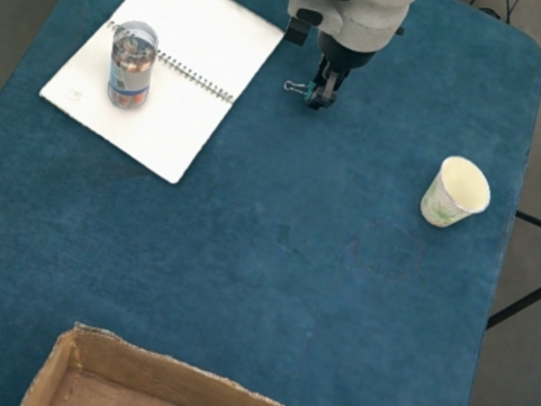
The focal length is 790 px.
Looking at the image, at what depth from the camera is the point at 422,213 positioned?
108.3 cm

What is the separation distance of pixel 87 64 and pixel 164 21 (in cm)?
13.3

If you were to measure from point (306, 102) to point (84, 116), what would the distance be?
0.30 meters

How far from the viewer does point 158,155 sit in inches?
39.78

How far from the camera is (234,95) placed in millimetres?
1081

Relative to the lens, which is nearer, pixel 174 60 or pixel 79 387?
pixel 79 387

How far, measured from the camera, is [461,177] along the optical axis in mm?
1062

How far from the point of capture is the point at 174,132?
103.0 centimetres

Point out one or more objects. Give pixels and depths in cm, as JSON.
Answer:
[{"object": "white paper cup", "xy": [469, 197], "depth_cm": 106.5}, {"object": "clear plastic jar", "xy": [135, 92], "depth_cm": 98.2}]

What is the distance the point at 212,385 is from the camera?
79.2 centimetres

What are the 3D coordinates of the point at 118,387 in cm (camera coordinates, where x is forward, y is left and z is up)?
(89.0, 17.1, -20.8)

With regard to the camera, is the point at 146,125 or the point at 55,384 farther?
the point at 146,125

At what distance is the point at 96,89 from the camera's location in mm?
1028

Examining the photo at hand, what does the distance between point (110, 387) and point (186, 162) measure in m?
0.30

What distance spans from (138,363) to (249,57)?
1.616ft

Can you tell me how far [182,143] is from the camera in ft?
3.37

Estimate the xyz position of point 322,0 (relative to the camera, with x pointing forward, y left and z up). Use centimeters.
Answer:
(90.7, -5.9, 23.3)
